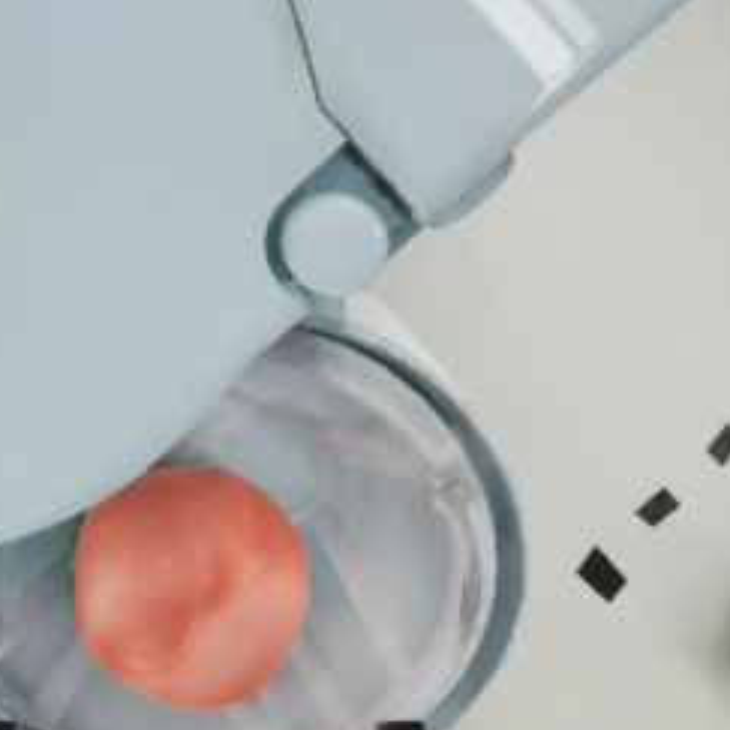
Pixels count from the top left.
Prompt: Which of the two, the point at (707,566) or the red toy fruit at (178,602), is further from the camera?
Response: the point at (707,566)

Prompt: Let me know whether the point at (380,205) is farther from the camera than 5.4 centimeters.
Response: yes

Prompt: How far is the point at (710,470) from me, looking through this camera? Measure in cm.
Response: 37.0 centimeters

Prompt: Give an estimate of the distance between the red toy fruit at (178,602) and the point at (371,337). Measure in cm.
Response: 6.0 centimeters

